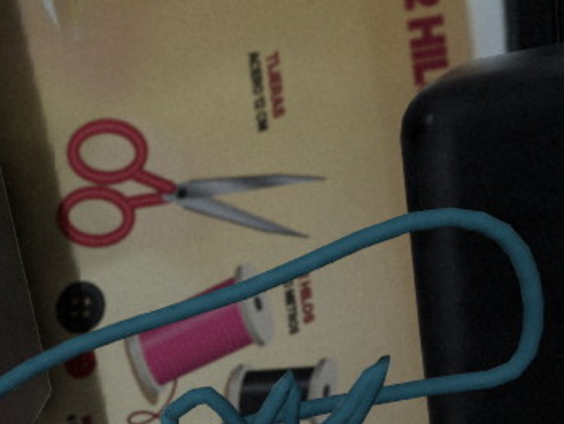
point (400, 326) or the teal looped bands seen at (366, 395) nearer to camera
The teal looped bands seen at (366, 395)

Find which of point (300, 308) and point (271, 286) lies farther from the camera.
Point (300, 308)

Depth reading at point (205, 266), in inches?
Approx. 9.3 in

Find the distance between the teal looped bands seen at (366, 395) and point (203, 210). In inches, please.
Approx. 6.0 in

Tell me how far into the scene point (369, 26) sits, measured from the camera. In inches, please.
Approx. 8.4 in

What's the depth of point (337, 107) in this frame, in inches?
Approx. 8.7 in

